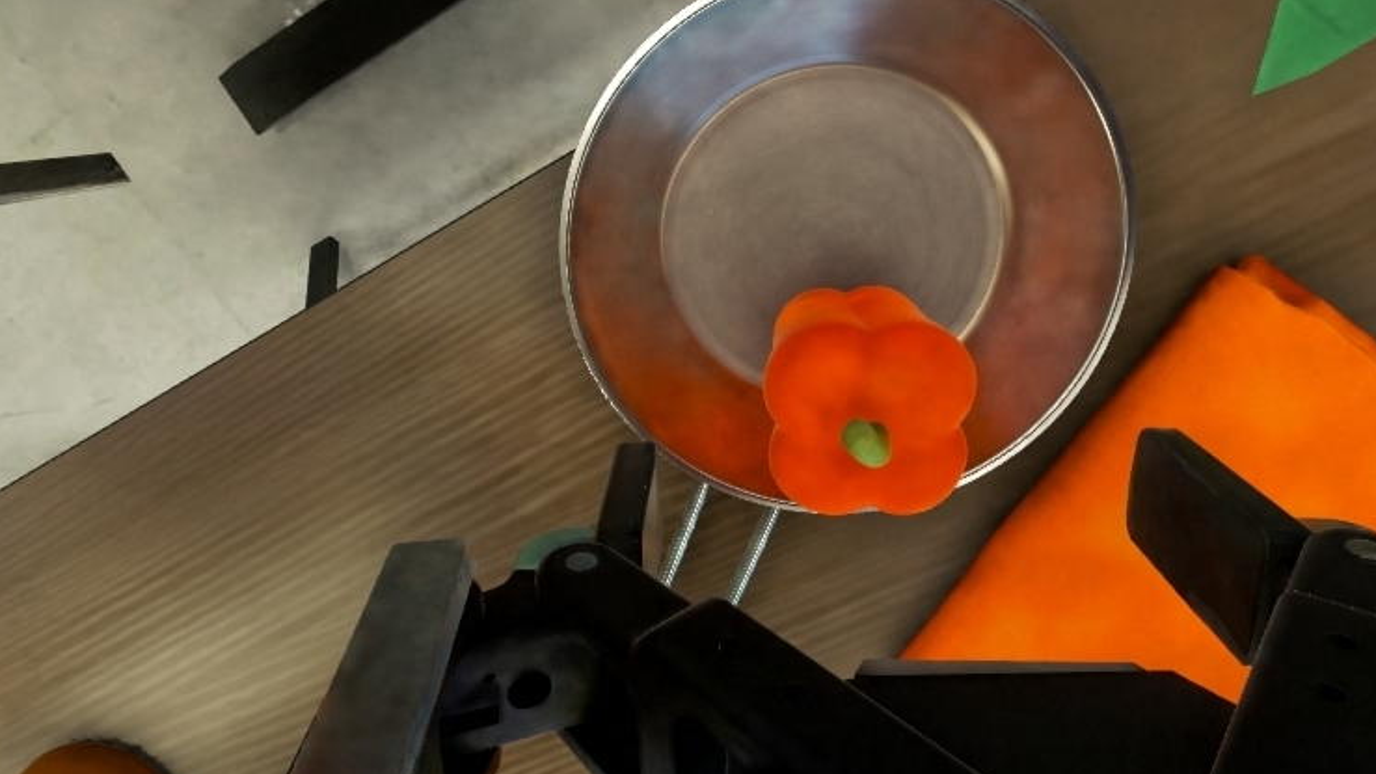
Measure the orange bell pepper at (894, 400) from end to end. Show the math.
Actual size ≈ 4.3 cm
Edge pixels: (765, 400), (973, 400)
Apparent size = 973 - 765 = 208 px
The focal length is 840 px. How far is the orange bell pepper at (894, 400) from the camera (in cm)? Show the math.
Depth = focal length × actual size / apparent size = 840 × 4.3 / 208 = 17.4 cm
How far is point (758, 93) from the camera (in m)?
0.21
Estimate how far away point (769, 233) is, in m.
0.22
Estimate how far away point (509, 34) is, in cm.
88.4
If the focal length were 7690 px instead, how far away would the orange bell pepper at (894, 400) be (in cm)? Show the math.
Depth = focal length × actual size / apparent size = 7690 × 4.3 / 208 = 159.0 cm
